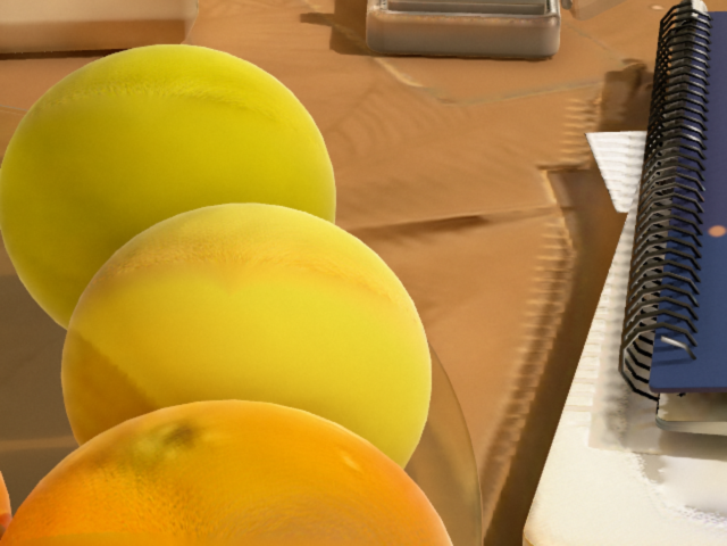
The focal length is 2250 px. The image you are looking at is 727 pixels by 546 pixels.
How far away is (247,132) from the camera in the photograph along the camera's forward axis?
1.627 feet

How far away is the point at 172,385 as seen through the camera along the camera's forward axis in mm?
424

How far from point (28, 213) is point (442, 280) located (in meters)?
0.123

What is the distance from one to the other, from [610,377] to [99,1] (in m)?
0.255

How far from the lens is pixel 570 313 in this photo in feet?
1.845

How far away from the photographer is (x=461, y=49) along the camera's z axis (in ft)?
2.318

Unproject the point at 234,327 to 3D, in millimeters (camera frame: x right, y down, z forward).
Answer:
(-24, 10, 424)

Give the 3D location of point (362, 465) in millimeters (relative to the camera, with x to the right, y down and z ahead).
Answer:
(0, 32, 380)

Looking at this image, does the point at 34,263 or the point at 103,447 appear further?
the point at 34,263

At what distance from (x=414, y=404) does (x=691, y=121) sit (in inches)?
6.94

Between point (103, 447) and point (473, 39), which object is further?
point (473, 39)

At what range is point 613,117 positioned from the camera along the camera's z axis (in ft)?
2.197

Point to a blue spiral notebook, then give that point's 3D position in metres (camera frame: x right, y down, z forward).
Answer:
(688, 402), at (0.071, 0.028, 0.490)

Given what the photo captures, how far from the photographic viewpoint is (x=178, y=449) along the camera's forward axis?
1.221 ft

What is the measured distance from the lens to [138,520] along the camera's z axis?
0.361m

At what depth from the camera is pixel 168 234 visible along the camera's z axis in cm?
44.3

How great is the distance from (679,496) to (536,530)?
3.3 centimetres

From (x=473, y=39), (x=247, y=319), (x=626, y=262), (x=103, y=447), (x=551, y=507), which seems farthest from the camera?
(x=473, y=39)
